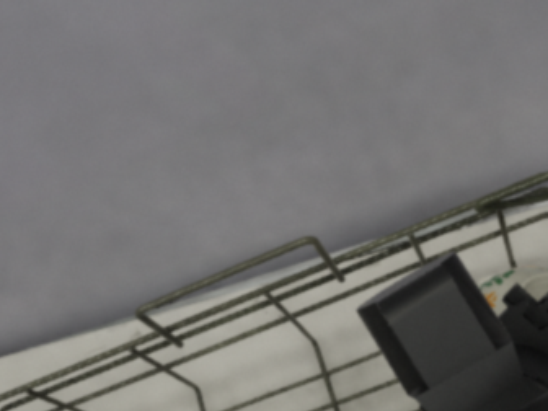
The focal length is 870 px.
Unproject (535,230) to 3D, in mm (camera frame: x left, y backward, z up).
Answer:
(-219, -732, -21)

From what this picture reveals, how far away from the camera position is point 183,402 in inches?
30.18

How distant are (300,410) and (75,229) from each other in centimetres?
24.2

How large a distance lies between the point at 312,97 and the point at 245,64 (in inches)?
2.56

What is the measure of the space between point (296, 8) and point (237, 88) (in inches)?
3.07

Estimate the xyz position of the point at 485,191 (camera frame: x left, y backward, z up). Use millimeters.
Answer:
(-186, -771, 12)

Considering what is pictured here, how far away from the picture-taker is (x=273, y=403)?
0.74 meters

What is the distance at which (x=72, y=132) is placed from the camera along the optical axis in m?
0.57

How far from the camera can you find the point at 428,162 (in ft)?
2.31

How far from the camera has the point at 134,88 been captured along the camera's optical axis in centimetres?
54.6

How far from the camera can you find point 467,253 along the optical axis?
29.23 inches

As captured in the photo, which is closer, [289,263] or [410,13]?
[410,13]

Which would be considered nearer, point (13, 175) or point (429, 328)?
point (429, 328)

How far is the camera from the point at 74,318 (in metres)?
0.84

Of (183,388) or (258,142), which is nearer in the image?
(258,142)

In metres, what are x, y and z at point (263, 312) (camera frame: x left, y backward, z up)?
(0.010, -0.778, -0.096)

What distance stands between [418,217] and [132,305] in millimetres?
287

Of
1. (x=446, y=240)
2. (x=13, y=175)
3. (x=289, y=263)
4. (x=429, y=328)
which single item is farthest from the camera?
(x=289, y=263)

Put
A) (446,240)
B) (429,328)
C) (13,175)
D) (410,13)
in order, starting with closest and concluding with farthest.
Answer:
(429,328), (410,13), (13,175), (446,240)

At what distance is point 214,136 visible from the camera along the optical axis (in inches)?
24.05

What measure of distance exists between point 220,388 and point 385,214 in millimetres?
213

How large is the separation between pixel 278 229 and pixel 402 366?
35.0cm

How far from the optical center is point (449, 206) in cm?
78.3
